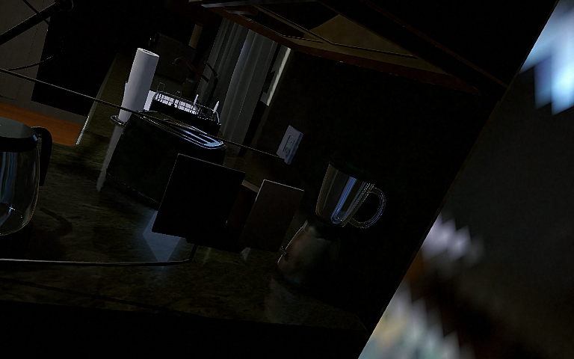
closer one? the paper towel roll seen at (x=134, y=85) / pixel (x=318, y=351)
pixel (x=318, y=351)
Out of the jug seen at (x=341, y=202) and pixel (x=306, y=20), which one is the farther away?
pixel (x=306, y=20)
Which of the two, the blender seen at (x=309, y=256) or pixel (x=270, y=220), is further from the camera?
blender seen at (x=309, y=256)
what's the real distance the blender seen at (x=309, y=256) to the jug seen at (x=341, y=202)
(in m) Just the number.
0.136
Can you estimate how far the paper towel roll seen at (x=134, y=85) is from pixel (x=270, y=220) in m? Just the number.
1.025
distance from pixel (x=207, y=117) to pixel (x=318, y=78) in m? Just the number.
1.154
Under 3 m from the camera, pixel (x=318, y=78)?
yes
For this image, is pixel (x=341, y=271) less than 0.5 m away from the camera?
no
